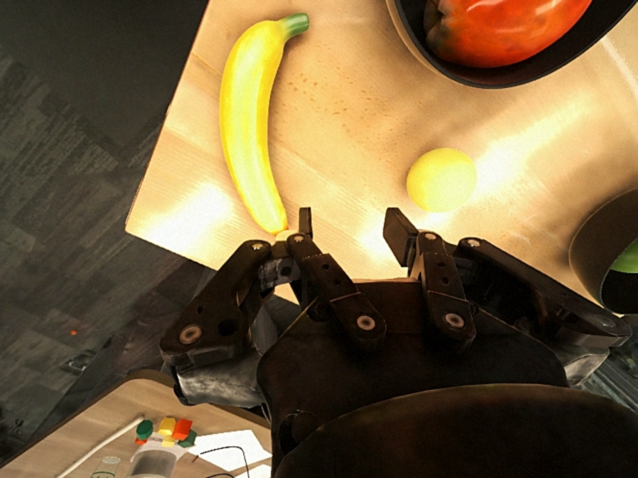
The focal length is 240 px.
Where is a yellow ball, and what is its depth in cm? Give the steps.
Position in the image: (445, 183)
Edge pixels: (432, 150), (452, 210)
Size in the image = sqrt((452 - 432)**2 + (210 - 150)**2) = 63 px
Real size ~ 5.6 cm
Distance from the camera = focal length * real size / size in the image = 240 * 5.6 / 63 = 21.3 cm
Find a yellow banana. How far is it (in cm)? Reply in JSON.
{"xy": [260, 199], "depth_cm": 21.8}
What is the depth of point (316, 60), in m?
0.198
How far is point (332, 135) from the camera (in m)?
0.228
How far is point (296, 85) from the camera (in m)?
0.206
